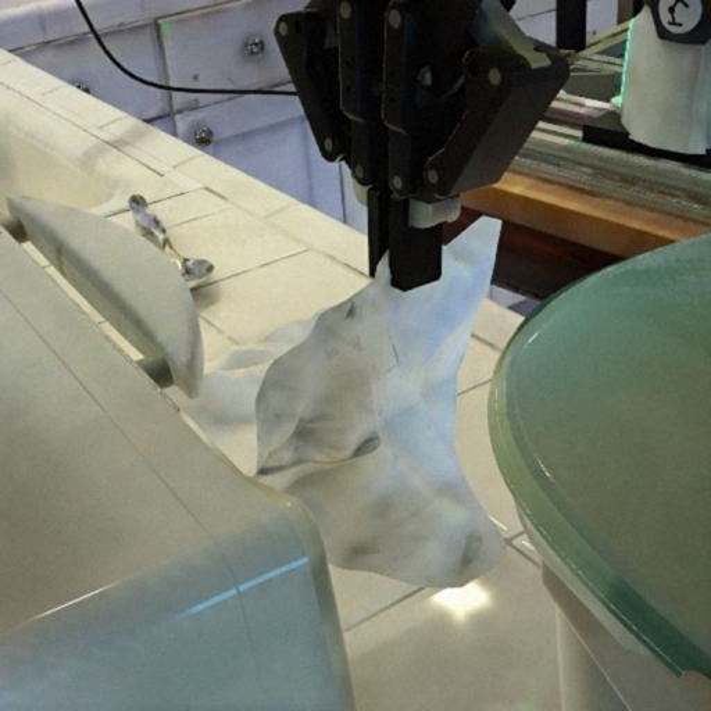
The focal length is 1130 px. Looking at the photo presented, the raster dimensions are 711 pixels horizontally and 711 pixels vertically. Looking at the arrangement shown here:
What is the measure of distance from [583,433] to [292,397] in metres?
0.24

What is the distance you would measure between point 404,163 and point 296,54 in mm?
69

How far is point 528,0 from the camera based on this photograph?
2.12 metres

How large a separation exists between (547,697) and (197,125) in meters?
1.52

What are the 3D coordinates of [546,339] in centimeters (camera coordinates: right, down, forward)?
(3.2, -0.3, 18.8)

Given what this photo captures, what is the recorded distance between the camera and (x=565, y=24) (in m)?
1.18

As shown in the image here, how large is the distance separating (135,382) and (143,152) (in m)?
0.80

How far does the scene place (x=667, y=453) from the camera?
0.534ft

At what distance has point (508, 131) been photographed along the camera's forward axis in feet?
1.21

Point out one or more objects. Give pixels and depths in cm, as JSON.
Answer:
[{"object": "small white sheet", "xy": [358, 450], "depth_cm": 45.3}, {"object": "metal utensil", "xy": [190, 267], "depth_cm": 78.0}]

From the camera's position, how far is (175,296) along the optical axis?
30.1 cm

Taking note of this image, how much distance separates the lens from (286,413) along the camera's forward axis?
1.310 feet

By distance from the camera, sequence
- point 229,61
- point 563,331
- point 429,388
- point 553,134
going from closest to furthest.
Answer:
point 563,331
point 429,388
point 553,134
point 229,61

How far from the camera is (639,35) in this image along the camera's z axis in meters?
0.92

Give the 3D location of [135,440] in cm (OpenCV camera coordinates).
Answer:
(-4.6, 1.8, 23.4)

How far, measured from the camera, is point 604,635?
0.16 meters

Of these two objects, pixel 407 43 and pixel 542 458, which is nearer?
pixel 542 458

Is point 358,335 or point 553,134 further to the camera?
point 553,134
